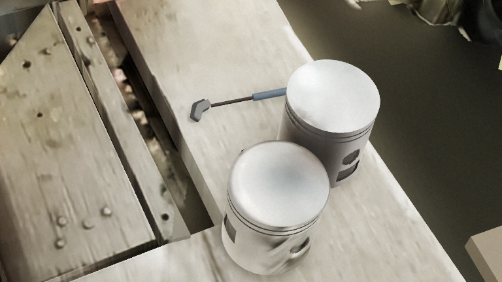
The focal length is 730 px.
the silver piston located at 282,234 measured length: 3.7 in
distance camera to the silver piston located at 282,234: 18.4 in
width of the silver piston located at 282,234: 2.6 in
